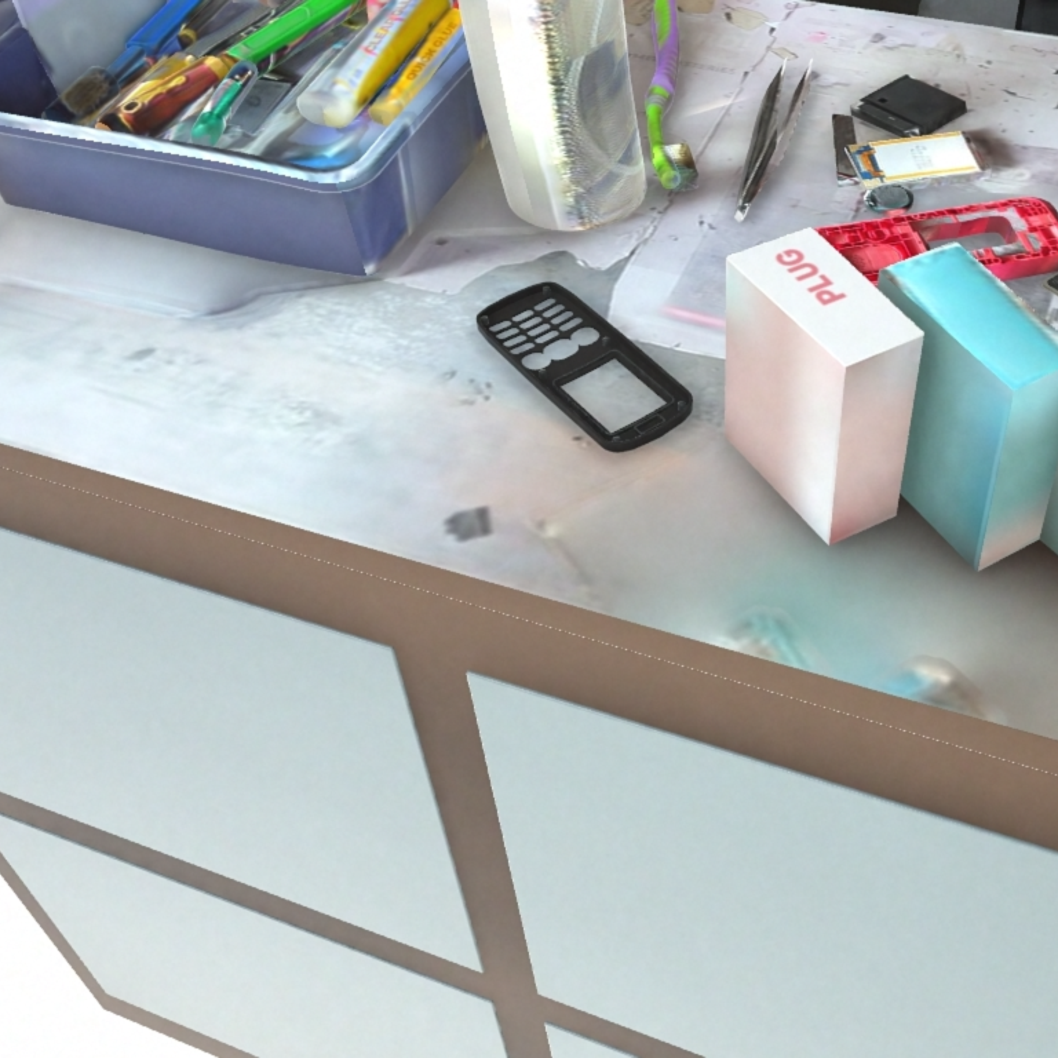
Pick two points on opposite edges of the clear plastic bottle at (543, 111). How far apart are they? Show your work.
Real size ≈ 6.9 cm
Endpoints: (485, 119), (633, 100)
Size in the image = √((633 - 485)² + (119 - 100)²) = 149 px
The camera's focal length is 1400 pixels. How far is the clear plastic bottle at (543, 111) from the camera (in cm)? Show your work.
Distance = focal length · real size / size in the image = 1400 · 6.9 / 149 = 64.8 cm
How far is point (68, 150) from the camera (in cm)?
65.3
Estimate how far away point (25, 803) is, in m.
0.927
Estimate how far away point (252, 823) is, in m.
0.792
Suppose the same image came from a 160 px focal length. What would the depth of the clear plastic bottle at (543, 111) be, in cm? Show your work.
Distance = focal length · real size / size in the image = 160 · 6.9 / 149 = 7.4 cm
